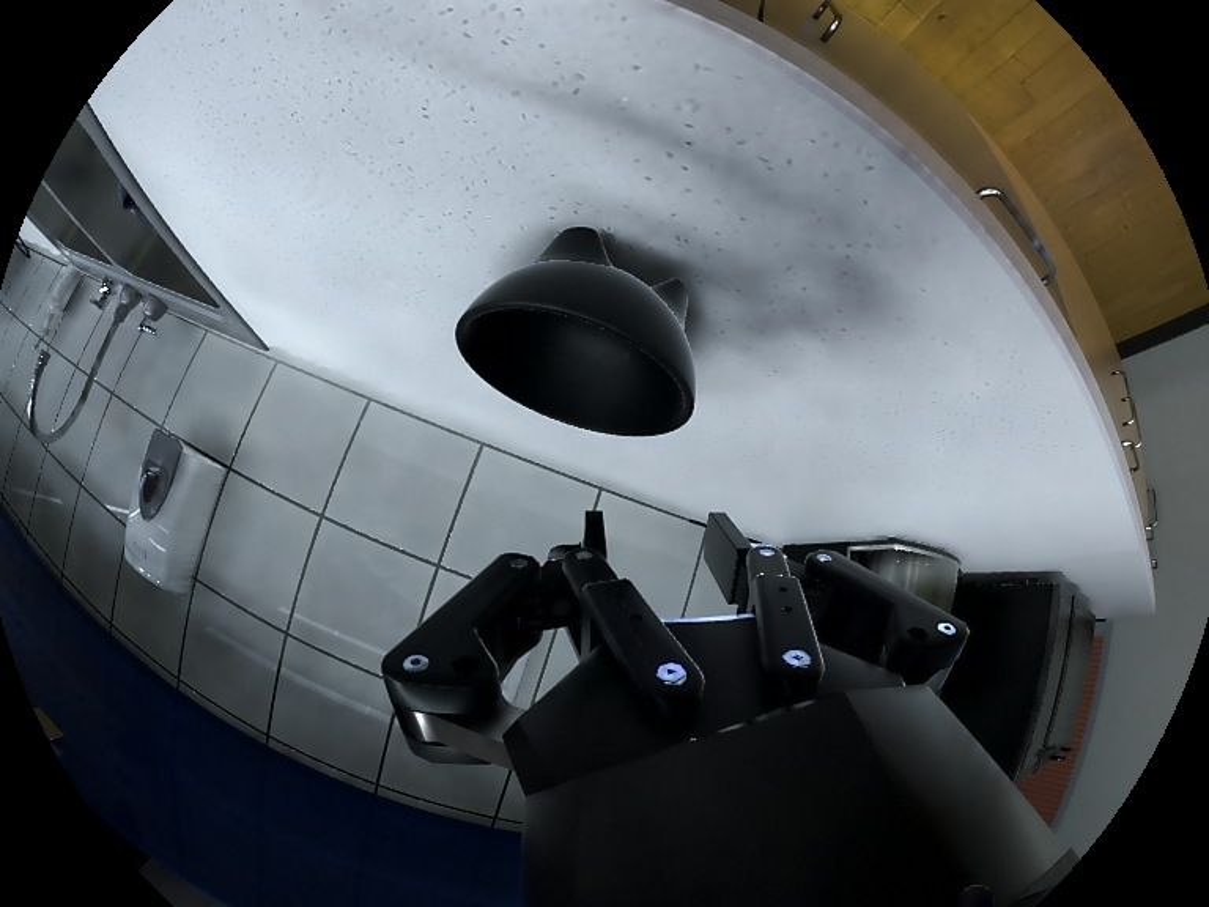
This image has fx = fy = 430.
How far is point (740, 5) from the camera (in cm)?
16.9
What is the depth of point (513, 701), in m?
0.578
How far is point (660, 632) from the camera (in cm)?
8.1
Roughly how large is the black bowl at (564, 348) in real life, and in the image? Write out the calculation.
Real size ≈ 9.8 cm
Edges: (495, 281), (695, 398)
Size in pixels = sqrt((695 - 495)^2 + (398 - 281)^2) = 232 px
